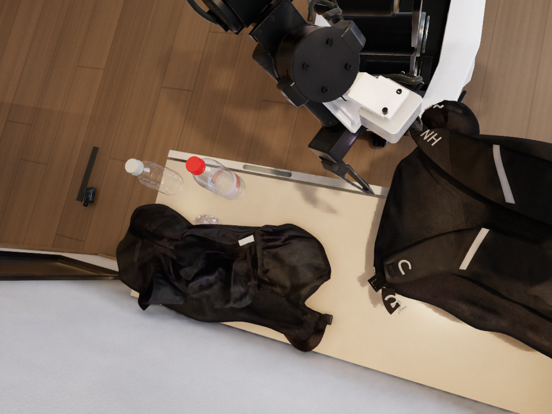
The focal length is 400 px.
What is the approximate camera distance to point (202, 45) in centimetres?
180.2

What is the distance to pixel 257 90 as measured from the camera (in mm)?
1693

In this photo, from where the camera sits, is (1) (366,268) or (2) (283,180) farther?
(2) (283,180)

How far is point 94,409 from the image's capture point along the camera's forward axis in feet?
1.24

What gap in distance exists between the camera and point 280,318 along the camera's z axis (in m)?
0.82

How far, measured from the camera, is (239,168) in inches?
37.42

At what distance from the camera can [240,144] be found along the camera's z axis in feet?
5.49

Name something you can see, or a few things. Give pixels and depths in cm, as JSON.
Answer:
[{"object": "clear plastic bottle", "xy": [161, 183], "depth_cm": 88.6}, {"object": "black bag", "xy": [213, 285], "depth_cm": 80.3}]

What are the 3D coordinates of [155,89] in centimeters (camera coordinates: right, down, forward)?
(-54.4, -53.0, 182.8)

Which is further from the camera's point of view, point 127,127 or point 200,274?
point 127,127

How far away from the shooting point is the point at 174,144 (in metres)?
1.75

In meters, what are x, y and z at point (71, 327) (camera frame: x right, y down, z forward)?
(-0.309, 0.182, 0.611)

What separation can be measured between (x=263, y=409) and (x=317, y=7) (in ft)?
1.96

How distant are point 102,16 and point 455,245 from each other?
2.04 meters

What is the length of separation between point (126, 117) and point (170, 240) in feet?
4.03

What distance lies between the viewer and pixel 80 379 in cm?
43.5

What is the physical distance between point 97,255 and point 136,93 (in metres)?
0.75

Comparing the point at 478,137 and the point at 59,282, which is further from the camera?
the point at 59,282
